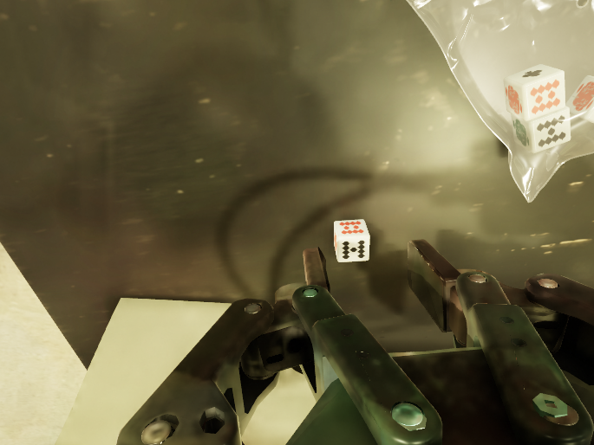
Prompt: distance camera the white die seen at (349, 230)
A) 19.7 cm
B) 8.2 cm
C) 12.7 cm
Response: A

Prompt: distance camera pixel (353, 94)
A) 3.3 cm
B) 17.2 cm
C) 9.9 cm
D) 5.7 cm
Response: B

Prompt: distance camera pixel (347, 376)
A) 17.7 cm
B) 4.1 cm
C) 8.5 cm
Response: C

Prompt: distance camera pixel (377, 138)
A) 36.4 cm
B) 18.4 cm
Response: B

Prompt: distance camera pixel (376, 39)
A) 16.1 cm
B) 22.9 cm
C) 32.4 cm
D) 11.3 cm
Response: A

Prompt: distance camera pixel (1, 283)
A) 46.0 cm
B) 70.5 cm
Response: B

